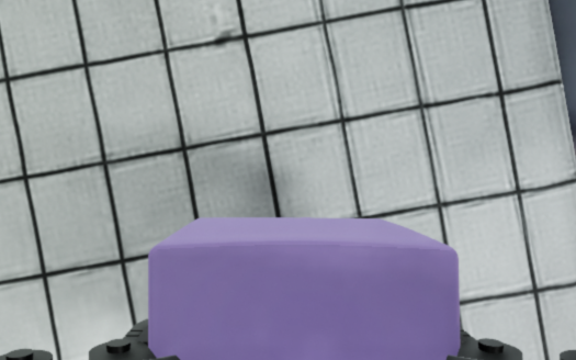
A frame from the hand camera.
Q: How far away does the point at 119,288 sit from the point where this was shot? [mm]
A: About 221 mm.
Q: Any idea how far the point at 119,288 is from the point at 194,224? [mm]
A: About 95 mm.
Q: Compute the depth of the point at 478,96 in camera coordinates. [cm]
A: About 22.7 cm.
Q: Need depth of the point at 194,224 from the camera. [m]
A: About 0.148 m.
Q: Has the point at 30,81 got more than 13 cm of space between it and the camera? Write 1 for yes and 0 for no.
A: 1
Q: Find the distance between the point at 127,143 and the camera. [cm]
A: About 22.0 cm.
